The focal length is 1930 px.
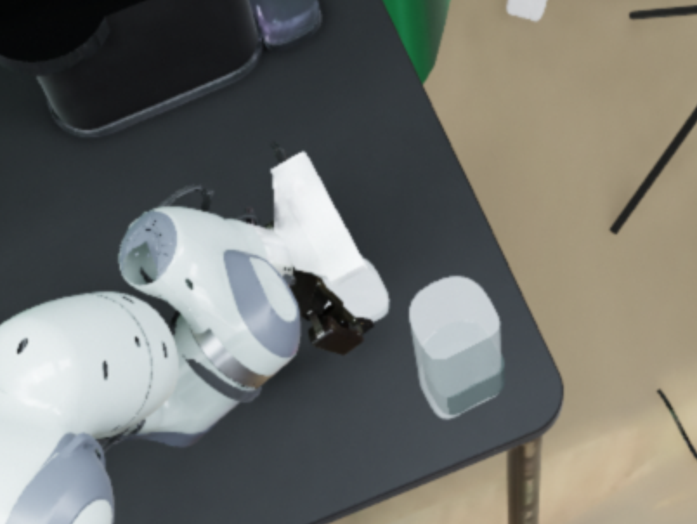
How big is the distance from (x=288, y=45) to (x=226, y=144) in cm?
13.9

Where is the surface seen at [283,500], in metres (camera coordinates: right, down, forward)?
(-0.068, 0.251, 2.028)

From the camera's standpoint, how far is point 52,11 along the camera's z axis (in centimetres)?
200.5

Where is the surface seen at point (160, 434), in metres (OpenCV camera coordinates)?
(-0.168, 0.154, 1.719)

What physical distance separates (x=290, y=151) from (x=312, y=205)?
1.181 feet

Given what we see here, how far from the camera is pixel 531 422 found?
6.685ft

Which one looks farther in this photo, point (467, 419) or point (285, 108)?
point (285, 108)

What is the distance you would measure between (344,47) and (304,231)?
0.459 metres

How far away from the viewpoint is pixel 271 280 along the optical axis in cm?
172.5

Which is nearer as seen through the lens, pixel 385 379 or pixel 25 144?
pixel 385 379

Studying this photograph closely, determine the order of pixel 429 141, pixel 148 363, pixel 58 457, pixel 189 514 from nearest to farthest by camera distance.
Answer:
pixel 58 457, pixel 148 363, pixel 189 514, pixel 429 141

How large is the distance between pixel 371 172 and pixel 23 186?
1.308ft

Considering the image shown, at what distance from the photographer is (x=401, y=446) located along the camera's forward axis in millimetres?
2040

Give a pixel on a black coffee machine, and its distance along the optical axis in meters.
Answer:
[160,25], 2.056 meters

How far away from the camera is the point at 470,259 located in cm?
211.3

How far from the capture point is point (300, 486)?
2.032 m

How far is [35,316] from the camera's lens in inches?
55.61

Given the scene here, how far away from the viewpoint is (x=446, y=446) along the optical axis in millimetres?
2035
